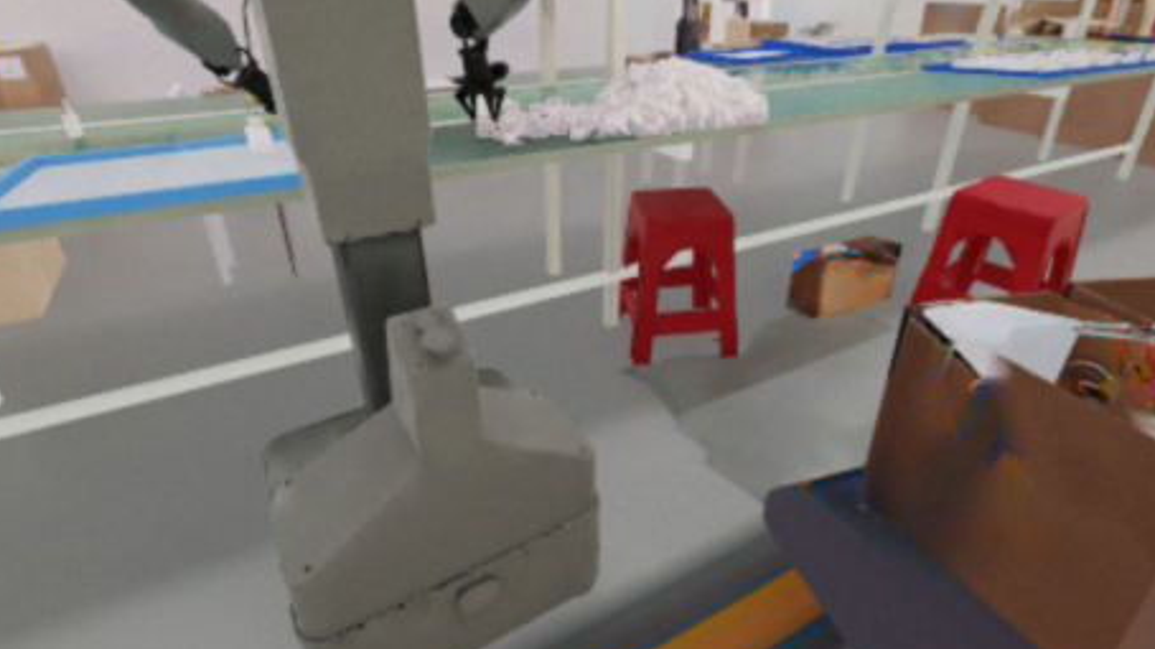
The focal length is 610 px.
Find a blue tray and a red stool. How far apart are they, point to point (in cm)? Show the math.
Blue tray: at (16, 194), depth ≈ 101.1 cm
Red stool: at (690, 220), depth ≈ 169.7 cm
Offset in the image plane ≈ 123.0 cm
Depth offset = 169.7 − 101.1 = 68.6 cm
Straight-line distance = √(offset in the image plane² + depth offset²) = √(123.0² + 68.6²) = 140.8 cm
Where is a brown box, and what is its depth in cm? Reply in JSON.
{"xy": [1125, 561], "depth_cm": 77.9}
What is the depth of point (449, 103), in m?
1.804
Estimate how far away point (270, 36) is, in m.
0.739
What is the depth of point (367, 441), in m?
0.911
